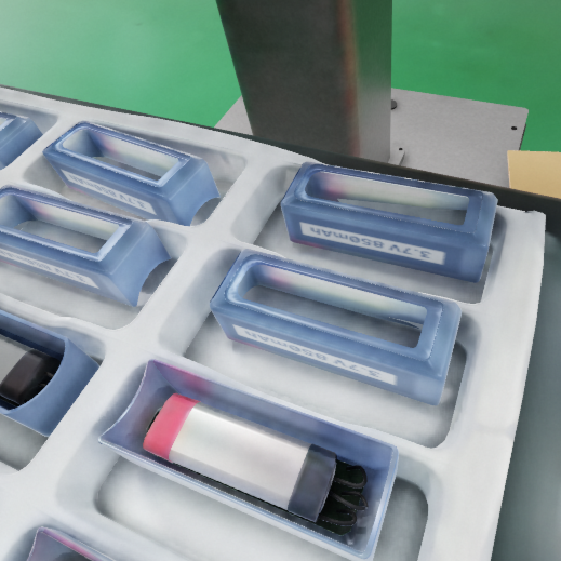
Q: Is distance camera to the empty housing near 248,323 smaller than 10 cm? Write 1 for yes and 0 for no.
A: 0
Q: Is the surface at 93,326 or the surface at 416,437 the nearer one?
A: The surface at 416,437 is nearer.
Q: How far off is the surface at 249,35 from whoever took this picture?
A: 47.2 cm from the camera.
